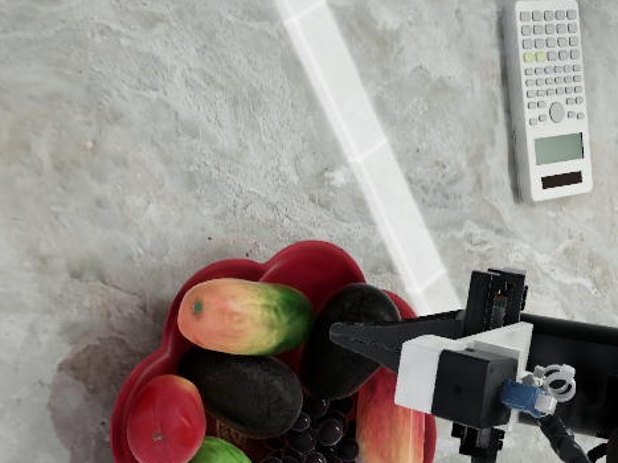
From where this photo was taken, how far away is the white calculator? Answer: 83.8 cm
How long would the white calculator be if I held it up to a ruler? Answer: 16.6 cm
